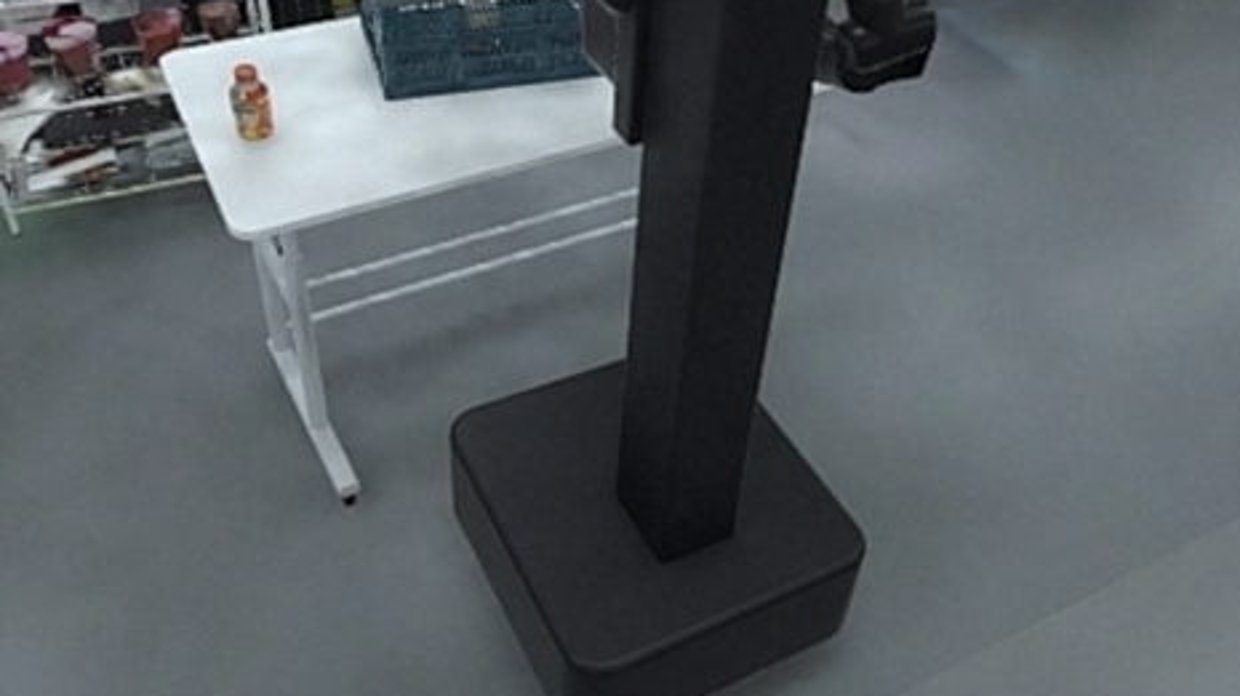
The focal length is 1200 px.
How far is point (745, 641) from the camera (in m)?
2.020
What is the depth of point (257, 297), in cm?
291.9
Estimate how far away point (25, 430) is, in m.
2.556
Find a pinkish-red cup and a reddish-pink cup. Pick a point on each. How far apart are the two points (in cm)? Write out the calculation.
Pinkish-red cup: pixel (73, 54), depth ≈ 292.5 cm
Reddish-pink cup: pixel (156, 46), depth ≈ 299.6 cm
Difference in the image plane ≈ 17.3 cm
Depth difference = 299.6 − 292.5 = 7.1 cm
Total distance = √(difference in the image plane² + depth difference²) = √(17.3² + 7.1²) = 18.7 cm
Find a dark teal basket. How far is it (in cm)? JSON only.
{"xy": [521, 60], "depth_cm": 226.7}
